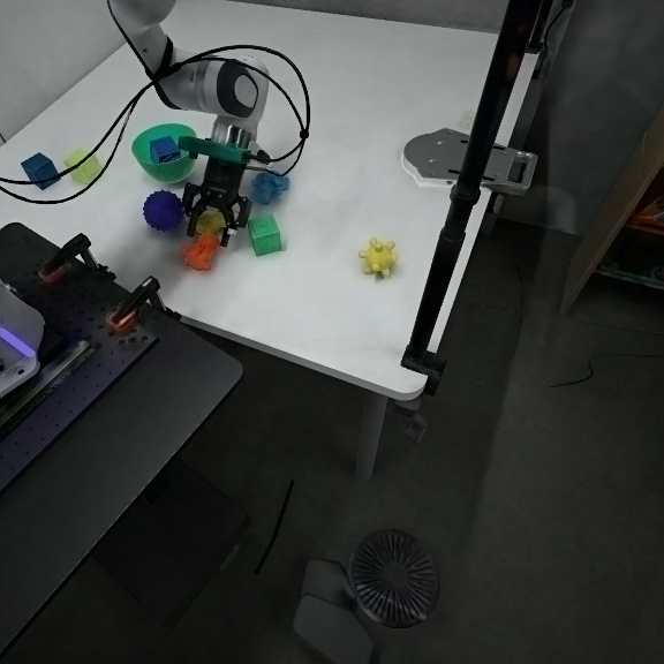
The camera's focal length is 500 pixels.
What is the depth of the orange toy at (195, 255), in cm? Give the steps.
True size: about 7.3 cm
Endpoints: (191, 267), (204, 234)
Size in the image = sqrt((204 - 191)^2 + (267 - 234)^2) = 35 px
Distance = focal length * true size / size in the image = 500 * 7.3 / 35 = 104.3 cm
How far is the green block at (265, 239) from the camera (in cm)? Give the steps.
True size: about 7.5 cm
Endpoints: (260, 216), (269, 253)
Size in the image = sqrt((269 - 260)^2 + (253 - 216)^2) = 38 px
Distance = focal length * true size / size in the image = 500 * 7.5 / 38 = 98.7 cm
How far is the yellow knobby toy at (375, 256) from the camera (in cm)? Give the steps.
True size: about 7.2 cm
Endpoints: (358, 254), (397, 260)
Size in the image = sqrt((397 - 358)^2 + (260 - 254)^2) = 39 px
Distance = focal length * true size / size in the image = 500 * 7.2 / 39 = 92.3 cm
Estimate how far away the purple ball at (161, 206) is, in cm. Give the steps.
True size: about 8.0 cm
Endpoints: (158, 191), (167, 230)
Size in the image = sqrt((167 - 158)^2 + (230 - 191)^2) = 40 px
Distance = focal length * true size / size in the image = 500 * 8.0 / 40 = 100.0 cm
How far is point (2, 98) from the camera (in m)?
1.28
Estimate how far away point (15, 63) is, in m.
1.29
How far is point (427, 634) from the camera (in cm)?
124.0
